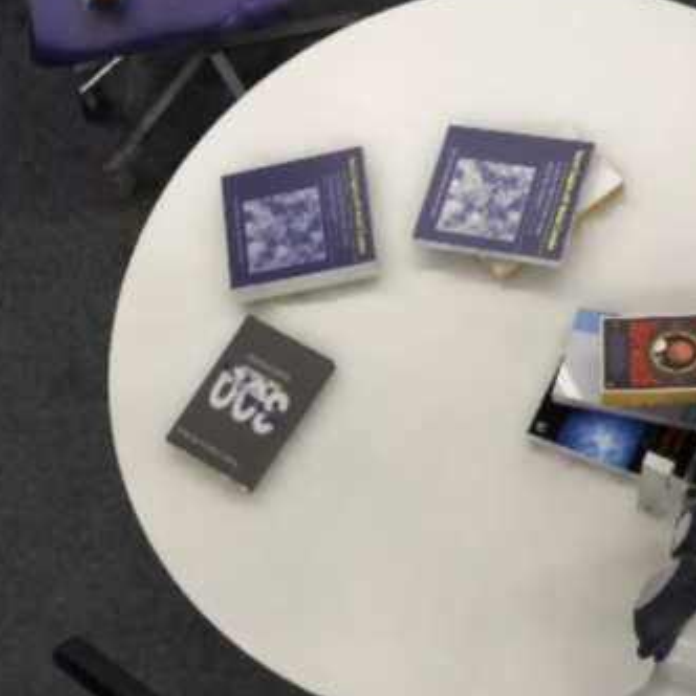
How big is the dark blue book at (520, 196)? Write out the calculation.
Real span: about 22.9 cm
Edges: (430, 182), (578, 205)
Span in the image = sqrt((578 - 430)^2 + (205 - 182)^2) = 150 px
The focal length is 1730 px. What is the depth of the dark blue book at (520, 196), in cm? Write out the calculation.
Depth = focal length * real span / span in the image = 1730 * 22.9 / 150 = 264.1 cm
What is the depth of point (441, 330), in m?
2.586
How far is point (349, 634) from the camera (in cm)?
247.1
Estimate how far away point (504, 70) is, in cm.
270.1
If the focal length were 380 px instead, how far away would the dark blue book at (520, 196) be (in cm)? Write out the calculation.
Depth = focal length * real span / span in the image = 380 * 22.9 / 150 = 58.0 cm
